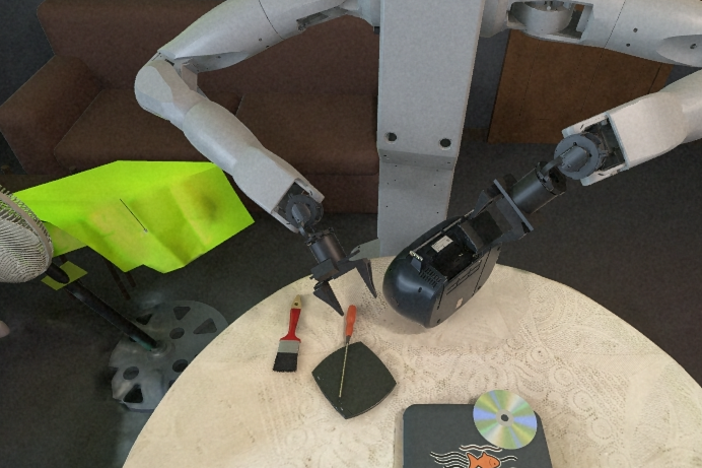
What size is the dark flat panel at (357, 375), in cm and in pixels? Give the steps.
Physical size: about 14.0 cm
Edge pixels: (326, 399), (380, 359)
Apparent size = sqrt((380 - 326)^2 + (399 - 359)^2) = 67 px
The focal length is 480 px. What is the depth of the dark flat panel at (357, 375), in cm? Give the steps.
Depth = focal length * physical size / apparent size = 480 * 14.0 / 67 = 100.3 cm
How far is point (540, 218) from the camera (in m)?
0.811
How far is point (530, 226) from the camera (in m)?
0.777
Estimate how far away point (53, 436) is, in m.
1.722
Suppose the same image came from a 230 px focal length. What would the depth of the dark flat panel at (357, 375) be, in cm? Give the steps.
Depth = focal length * physical size / apparent size = 230 * 14.0 / 67 = 48.1 cm
